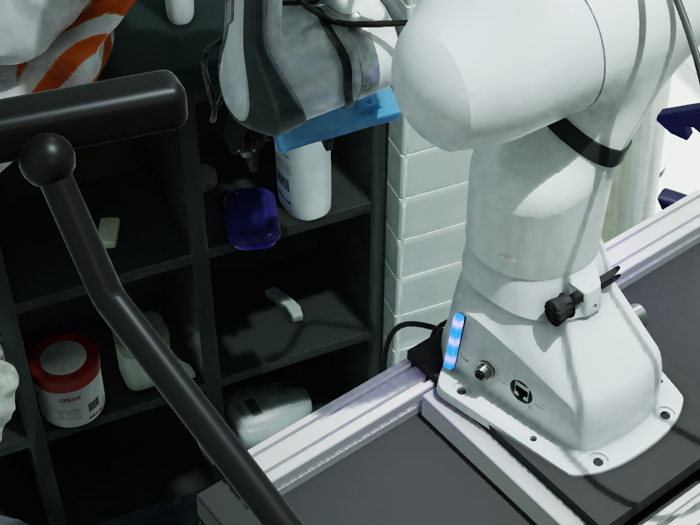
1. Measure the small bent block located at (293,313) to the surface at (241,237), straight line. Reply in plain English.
Around 1 foot, point to point.
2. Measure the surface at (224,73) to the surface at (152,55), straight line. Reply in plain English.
Around 1 foot, point to point.
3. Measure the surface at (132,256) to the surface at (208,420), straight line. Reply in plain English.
Around 3 feet, point to point.
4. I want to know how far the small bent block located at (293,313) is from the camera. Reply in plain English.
It's roughly 7 feet from the lens.
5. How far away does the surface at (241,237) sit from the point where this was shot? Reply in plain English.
Estimated at 6 feet.
